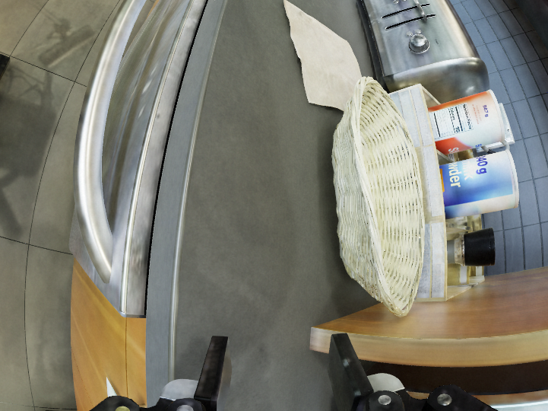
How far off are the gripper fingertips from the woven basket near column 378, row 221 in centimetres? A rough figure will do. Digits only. 23
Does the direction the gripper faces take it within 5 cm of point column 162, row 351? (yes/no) no
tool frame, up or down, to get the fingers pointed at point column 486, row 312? down
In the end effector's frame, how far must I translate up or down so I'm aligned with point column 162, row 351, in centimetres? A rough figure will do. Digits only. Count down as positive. 2
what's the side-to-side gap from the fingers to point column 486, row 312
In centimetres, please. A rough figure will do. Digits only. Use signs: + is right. 18
